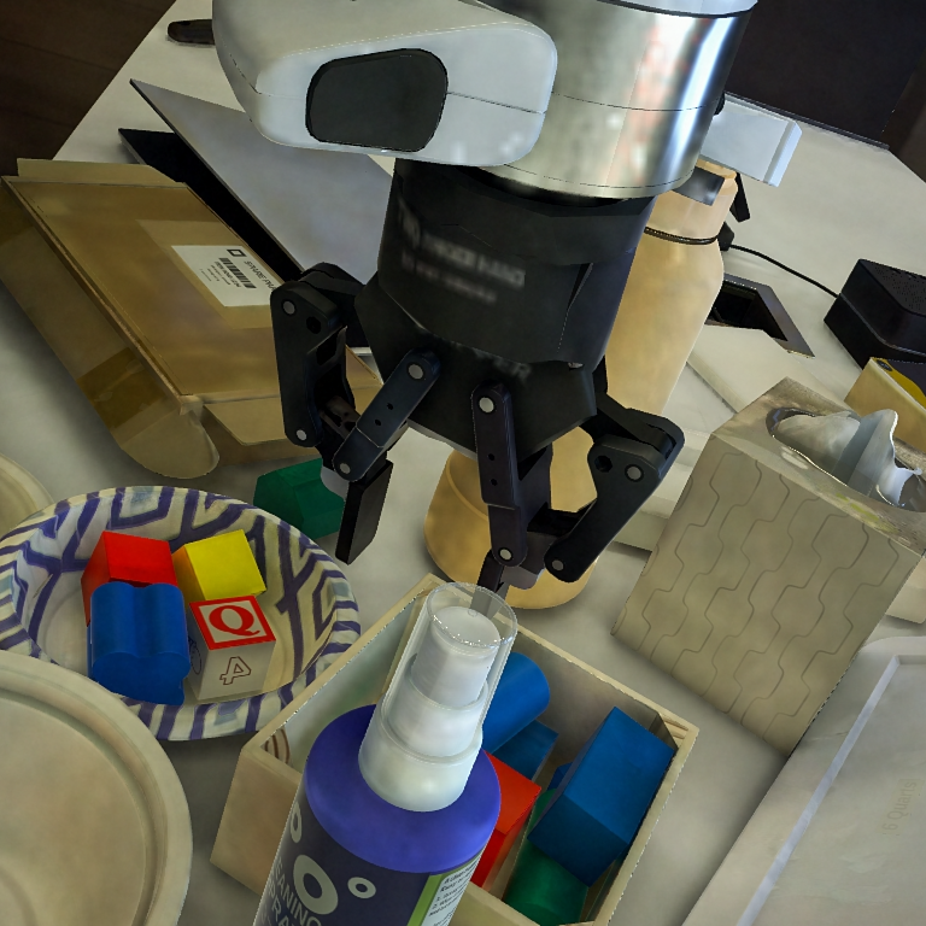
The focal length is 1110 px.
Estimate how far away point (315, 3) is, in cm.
25.4
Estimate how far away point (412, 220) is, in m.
0.30
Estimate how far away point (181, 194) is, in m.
0.76
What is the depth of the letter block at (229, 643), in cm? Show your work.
True span ≈ 3.9 cm
Opposite edges: (224, 598), (235, 693)
Apparent span = √((235 − 224)² + (693 − 598)²) = 96 px
Distance from the camera = focal length × true span ÷ apparent span = 1110 × 3.9 ÷ 96 = 45.1 cm
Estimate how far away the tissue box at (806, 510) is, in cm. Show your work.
True span ≈ 16.4 cm
Opposite edges: (688, 688), (872, 412)
Apparent span = √((872 − 688)² + (688 − 412)²) = 332 px
Distance from the camera = focal length × true span ÷ apparent span = 1110 × 16.4 ÷ 332 = 54.8 cm
